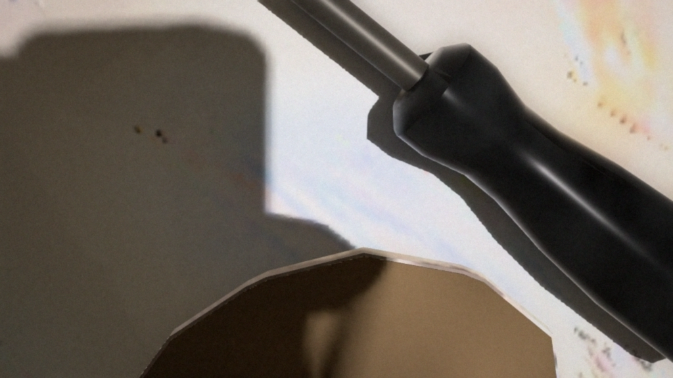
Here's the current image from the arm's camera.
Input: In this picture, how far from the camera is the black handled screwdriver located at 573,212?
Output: Approx. 11.8 centimeters
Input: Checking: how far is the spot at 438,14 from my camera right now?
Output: Approx. 12.9 centimeters
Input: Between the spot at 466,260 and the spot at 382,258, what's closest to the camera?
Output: The spot at 382,258
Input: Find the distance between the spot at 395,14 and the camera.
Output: Approx. 12.9 centimeters
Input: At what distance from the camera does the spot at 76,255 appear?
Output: Approx. 14.3 centimeters
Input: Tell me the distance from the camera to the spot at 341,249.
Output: Approx. 14.3 centimeters
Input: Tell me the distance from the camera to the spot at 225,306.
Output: Approx. 7.7 centimeters
